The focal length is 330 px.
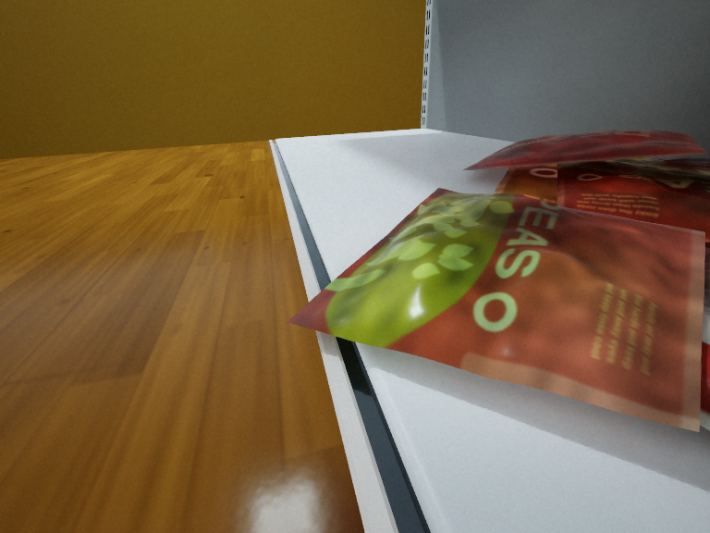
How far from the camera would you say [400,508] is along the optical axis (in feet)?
0.236

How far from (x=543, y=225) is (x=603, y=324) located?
53 mm

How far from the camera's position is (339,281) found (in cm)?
13.2

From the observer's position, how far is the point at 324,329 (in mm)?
106

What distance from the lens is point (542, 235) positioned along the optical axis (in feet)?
0.400

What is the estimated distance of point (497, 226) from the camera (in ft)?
0.447

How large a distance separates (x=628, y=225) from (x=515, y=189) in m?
0.125

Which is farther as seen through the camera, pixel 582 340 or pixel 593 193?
pixel 593 193

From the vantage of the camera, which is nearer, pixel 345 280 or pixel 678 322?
pixel 678 322

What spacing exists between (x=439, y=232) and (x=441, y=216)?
0.086ft

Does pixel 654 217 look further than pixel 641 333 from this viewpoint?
Yes

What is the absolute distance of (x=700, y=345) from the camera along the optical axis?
3.13 inches

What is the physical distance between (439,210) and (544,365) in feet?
0.366

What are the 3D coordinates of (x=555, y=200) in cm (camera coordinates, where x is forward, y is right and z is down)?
(20.9, 12.6, -4.2)

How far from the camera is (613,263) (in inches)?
4.08

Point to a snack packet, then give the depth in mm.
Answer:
(591,329), 84 mm

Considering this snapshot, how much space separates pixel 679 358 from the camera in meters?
0.078

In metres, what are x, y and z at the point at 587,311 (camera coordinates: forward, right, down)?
(0.088, 0.062, 0.012)
